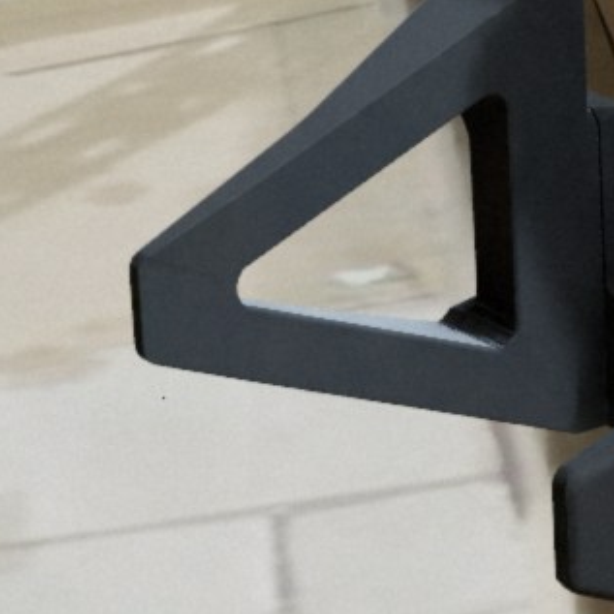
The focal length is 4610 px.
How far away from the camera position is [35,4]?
1.33m

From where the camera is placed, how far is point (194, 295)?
0.61 meters

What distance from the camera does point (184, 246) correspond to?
0.60 meters

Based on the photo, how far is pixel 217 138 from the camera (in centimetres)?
119.0

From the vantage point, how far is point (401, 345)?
0.63 m

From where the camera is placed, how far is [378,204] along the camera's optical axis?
1.12m

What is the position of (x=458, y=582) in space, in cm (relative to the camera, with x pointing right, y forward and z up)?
(3.0, 90.0, -5.4)

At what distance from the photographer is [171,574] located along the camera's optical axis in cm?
92.8

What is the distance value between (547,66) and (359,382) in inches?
1.97

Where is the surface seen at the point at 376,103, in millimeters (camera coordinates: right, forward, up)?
(9, 614, 27)

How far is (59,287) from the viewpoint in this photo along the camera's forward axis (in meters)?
1.10

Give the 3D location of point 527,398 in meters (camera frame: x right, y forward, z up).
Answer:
(0.031, 0.640, -0.013)

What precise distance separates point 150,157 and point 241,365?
0.57 m

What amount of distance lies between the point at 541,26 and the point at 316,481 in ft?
1.13

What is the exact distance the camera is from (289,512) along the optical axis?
3.109ft
